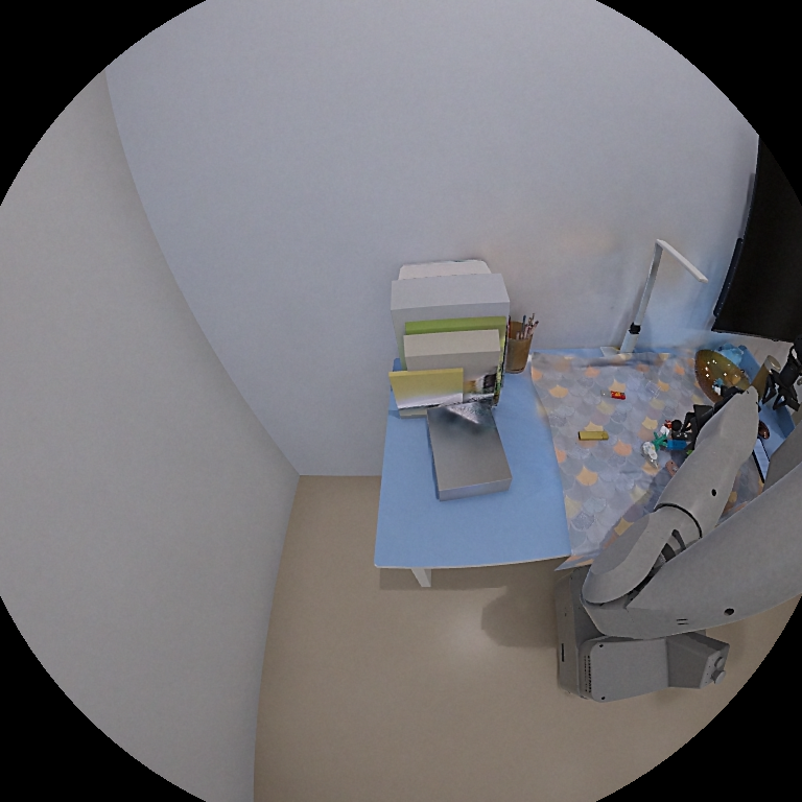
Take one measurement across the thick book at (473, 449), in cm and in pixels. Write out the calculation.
True span ≈ 15.0 cm
Edge pixels: (432, 455), (502, 445)
Span in pixels = √((502 - 432)² + (455 - 445)²) = 71 px
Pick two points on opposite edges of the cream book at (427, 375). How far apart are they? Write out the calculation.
True span ≈ 23.1 cm
Edge pixels: (389, 378), (497, 370)
Span in pixels = √((497 - 389)² + (378 - 370)²) = 108 px
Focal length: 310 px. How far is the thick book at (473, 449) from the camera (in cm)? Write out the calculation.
Distance = focal length · true span / span in pixels = 310 · 15.0 / 71 = 65.5 cm
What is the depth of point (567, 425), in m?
0.69
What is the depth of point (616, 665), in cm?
48.5
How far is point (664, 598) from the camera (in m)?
0.17
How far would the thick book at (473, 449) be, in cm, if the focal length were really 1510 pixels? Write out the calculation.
Distance = focal length · true span / span in pixels = 1510 · 15.0 / 71 = 319.0 cm
